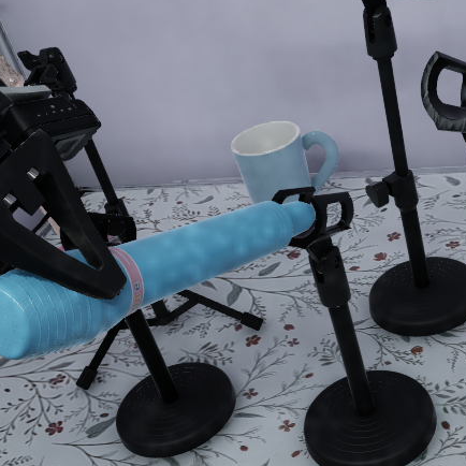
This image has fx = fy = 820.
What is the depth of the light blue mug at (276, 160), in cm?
97.4
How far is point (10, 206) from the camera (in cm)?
35.0
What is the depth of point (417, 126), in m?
1.039
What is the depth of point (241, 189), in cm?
111.4
